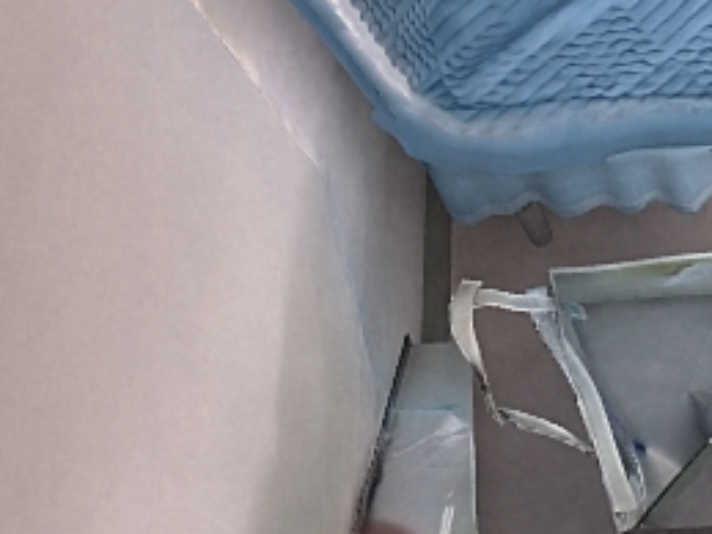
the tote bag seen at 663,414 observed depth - 1.155 m
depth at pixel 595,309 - 1.203 m
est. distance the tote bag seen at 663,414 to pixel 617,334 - 0.076 m
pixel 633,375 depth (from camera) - 1.175 m
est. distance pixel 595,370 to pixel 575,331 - 0.037 m
